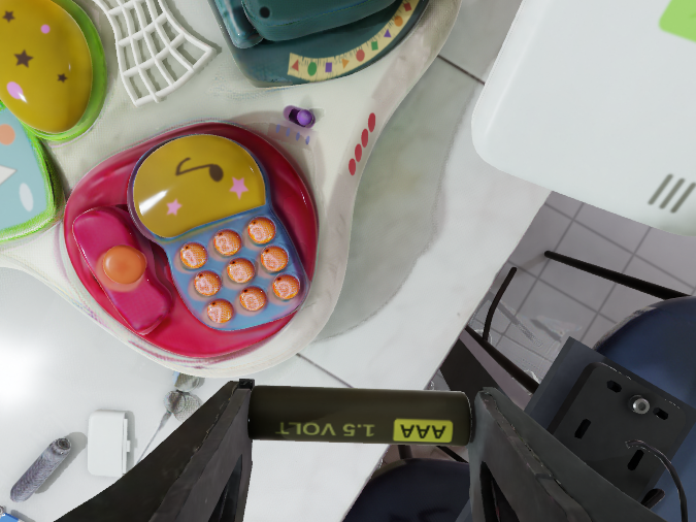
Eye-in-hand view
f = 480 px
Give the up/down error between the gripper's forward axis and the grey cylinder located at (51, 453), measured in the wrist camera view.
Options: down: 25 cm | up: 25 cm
down: 25 cm
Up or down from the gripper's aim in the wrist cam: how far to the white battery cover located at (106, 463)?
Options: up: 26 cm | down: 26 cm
down: 26 cm
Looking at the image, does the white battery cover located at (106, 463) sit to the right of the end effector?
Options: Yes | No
No
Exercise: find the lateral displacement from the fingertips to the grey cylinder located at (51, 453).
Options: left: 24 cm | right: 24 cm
left: 24 cm
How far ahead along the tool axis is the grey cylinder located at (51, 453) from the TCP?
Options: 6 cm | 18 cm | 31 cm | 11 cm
18 cm
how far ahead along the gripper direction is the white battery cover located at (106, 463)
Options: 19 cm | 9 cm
19 cm
